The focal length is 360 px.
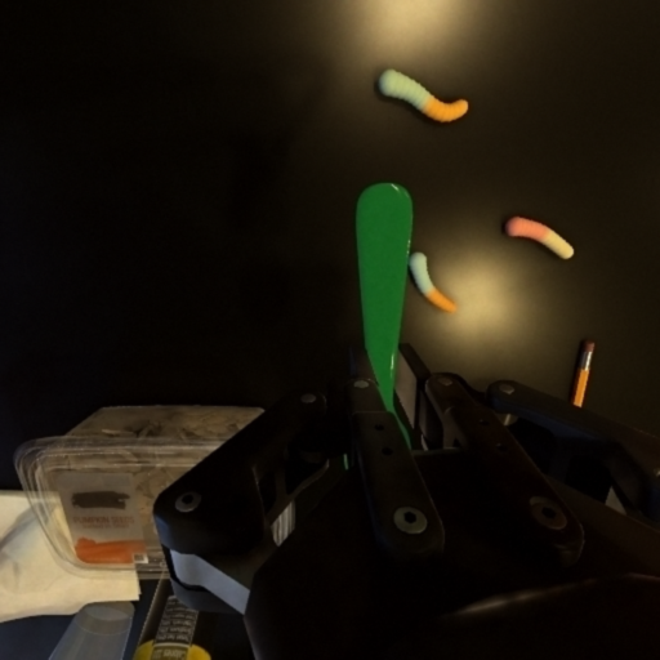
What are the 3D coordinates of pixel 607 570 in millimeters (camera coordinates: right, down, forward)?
(48, 42, 63)

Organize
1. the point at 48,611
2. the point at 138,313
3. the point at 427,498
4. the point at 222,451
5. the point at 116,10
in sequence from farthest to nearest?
1. the point at 48,611
2. the point at 138,313
3. the point at 116,10
4. the point at 222,451
5. the point at 427,498

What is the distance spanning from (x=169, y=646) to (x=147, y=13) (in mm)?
402

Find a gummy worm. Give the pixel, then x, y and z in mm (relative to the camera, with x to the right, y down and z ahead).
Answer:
(389,84), at (33, -135, 200)

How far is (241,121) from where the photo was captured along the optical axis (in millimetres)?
215

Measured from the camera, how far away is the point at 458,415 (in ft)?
0.318

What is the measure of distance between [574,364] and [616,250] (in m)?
0.096

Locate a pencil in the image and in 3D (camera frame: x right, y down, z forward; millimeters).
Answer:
[583,371], at (209, 35, 301)

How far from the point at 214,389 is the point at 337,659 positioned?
0.265 meters

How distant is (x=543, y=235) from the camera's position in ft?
0.801

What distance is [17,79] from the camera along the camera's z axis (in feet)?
0.656

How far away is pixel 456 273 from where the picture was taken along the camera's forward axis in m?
0.264

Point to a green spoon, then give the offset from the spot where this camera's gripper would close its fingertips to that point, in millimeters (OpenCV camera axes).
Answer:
[387,214], offset (0, -60, -27)

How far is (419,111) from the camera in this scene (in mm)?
217

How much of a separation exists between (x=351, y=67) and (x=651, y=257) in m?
0.249

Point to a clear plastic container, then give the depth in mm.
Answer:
(166, 418), 281 mm

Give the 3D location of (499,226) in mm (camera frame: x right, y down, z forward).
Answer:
(116, -71, 250)

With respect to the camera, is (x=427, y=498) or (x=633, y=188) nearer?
(x=427, y=498)

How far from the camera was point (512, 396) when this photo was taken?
0.375 ft

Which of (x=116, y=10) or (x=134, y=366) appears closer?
(x=116, y=10)

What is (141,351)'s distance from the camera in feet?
0.916
